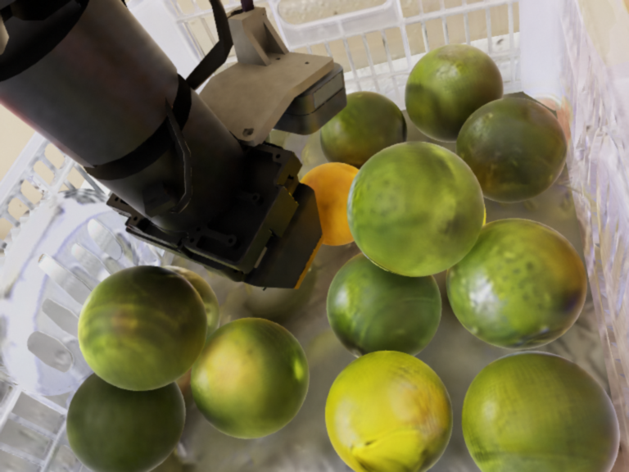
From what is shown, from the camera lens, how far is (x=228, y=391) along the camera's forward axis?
25.0 cm

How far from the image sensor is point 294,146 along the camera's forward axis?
1.419 ft

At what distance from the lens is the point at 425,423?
0.725 feet

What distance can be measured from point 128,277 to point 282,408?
0.09 m

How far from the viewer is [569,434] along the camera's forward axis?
194mm

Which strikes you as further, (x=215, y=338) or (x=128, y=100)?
(x=215, y=338)

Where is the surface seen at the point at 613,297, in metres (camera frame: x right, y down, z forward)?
(0.130, 0.027, 0.239)

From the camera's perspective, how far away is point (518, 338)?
24.2 centimetres

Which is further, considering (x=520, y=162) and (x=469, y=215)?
(x=520, y=162)

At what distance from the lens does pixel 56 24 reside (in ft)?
0.57

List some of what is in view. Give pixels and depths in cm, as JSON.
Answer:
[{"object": "lime", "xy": [513, 129], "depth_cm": 28.9}, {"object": "yellowish green citrus fruit", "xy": [253, 365], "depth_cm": 25.2}, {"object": "yellow citrus fruit", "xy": [385, 390], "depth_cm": 22.4}]

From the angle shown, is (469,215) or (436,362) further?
(436,362)

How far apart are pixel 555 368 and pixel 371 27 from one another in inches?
10.15

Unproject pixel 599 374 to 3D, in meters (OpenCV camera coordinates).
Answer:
(0.131, 0.064, 0.253)

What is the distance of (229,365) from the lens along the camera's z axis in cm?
25.3

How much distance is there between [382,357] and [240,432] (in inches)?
3.06

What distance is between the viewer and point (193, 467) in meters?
0.29

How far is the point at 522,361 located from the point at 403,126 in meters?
0.18
